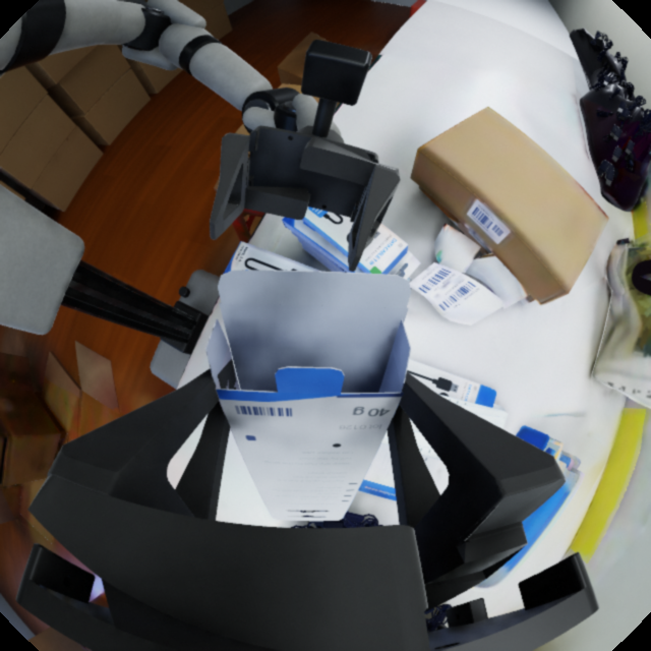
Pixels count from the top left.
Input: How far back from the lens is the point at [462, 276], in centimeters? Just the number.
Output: 40.2
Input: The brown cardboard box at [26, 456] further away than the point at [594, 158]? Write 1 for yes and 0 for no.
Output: 1
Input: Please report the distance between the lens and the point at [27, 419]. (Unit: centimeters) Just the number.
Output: 97.1
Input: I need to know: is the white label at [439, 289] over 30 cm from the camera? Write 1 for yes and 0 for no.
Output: 1
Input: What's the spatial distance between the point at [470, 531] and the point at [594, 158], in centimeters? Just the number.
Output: 93.4
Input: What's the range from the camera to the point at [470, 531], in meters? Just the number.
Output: 0.048
